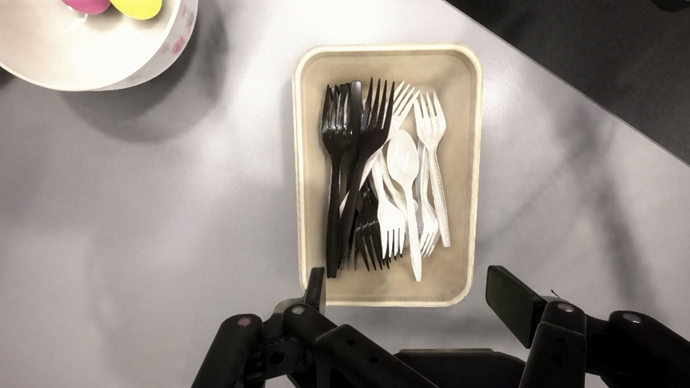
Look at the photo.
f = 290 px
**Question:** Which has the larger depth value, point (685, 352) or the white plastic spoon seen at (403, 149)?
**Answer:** Probably the white plastic spoon seen at (403, 149).

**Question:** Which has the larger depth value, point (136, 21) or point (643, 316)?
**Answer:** Probably point (136, 21).

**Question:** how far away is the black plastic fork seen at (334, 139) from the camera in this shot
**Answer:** Looks like 253 millimetres.

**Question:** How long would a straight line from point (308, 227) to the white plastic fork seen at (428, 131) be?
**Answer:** My estimate is 137 millimetres.

